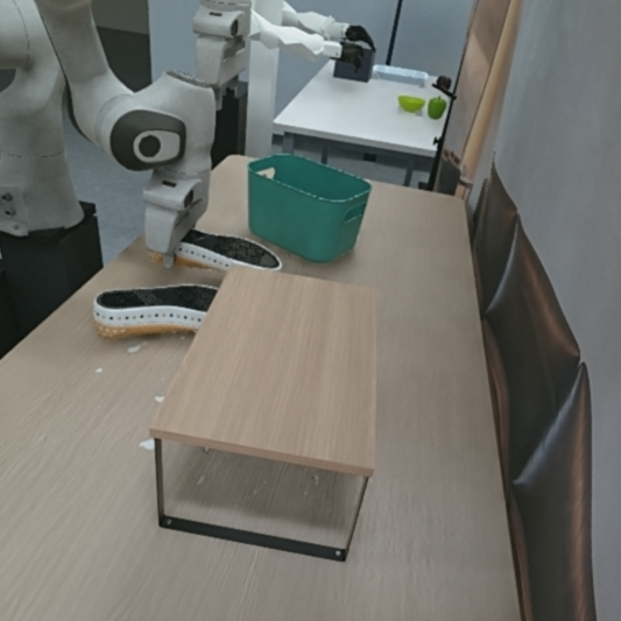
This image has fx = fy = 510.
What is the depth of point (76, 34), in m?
0.68
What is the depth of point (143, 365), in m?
0.74
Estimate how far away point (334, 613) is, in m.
0.49
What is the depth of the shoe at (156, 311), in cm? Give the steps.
Physical span ~ 7.5 cm
Edges: (154, 287), (158, 333)
Span in pixels = sqrt((158 - 154)**2 + (333 - 287)**2) = 46 px
Distance from the camera = focal length * physical span / span in pixels = 510 * 7.5 / 46 = 83.2 cm
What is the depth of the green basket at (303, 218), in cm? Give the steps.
Physical span ~ 24.3 cm
Edges: (248, 188), (359, 228)
Span in pixels = sqrt((359 - 248)**2 + (228 - 188)**2) = 118 px
Distance from the camera = focal length * physical span / span in pixels = 510 * 24.3 / 118 = 105.0 cm
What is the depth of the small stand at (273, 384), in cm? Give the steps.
Physical span ~ 32.4 cm
Edges: (244, 544), (294, 275)
Span in pixels = sqrt((294 - 244)**2 + (544 - 275)**2) = 274 px
Distance from the camera = focal length * physical span / span in pixels = 510 * 32.4 / 274 = 60.3 cm
